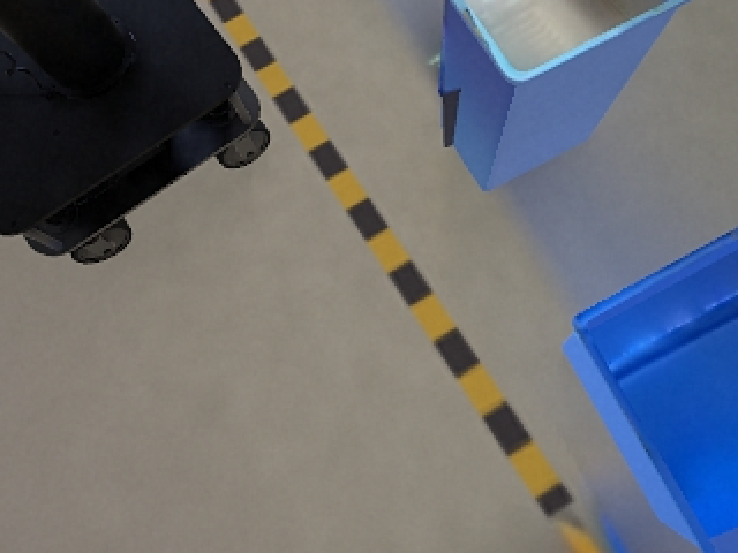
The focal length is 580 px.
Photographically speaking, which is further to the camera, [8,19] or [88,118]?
[88,118]

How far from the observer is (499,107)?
3.479 feet

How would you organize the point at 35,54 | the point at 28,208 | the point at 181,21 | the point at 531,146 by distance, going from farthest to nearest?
1. the point at 531,146
2. the point at 181,21
3. the point at 28,208
4. the point at 35,54

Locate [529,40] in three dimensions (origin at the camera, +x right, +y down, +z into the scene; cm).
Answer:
(28.7, -42.6, 99.8)

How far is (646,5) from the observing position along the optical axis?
996 mm

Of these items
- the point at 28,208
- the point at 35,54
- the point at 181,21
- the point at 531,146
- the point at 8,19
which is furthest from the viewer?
the point at 531,146

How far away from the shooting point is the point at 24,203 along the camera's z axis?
1109mm

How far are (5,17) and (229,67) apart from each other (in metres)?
0.385

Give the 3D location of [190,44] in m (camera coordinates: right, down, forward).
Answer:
(-0.371, -0.487, 1.166)

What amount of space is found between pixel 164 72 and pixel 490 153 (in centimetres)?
70.7

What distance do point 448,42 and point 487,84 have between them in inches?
5.92

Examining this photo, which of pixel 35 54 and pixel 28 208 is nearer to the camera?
pixel 35 54

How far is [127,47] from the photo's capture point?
1.162 meters

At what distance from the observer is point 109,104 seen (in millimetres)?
1147

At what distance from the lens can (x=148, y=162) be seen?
1.273 m

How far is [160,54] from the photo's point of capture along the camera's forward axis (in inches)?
45.92

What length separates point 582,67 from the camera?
1.011m

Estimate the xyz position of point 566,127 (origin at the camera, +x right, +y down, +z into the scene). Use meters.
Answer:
(0.450, -0.344, 1.287)

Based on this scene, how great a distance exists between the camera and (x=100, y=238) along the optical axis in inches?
53.28

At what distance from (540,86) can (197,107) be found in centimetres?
66.1

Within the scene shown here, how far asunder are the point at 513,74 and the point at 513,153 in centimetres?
35.8

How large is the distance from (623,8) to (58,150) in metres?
1.106
